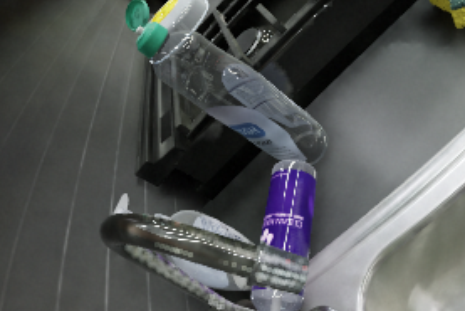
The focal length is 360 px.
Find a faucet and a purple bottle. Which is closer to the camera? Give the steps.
Faucet: pixel (168, 239), depth ~ 7.7 cm
Purple bottle: pixel (282, 222), depth ~ 32.1 cm
Depths: 7.7 < 32.1
Closer to the camera: faucet
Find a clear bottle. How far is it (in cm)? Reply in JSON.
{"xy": [277, 130], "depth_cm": 34.4}
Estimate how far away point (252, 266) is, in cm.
7.8
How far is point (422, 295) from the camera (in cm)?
34.1
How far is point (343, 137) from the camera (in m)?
0.379
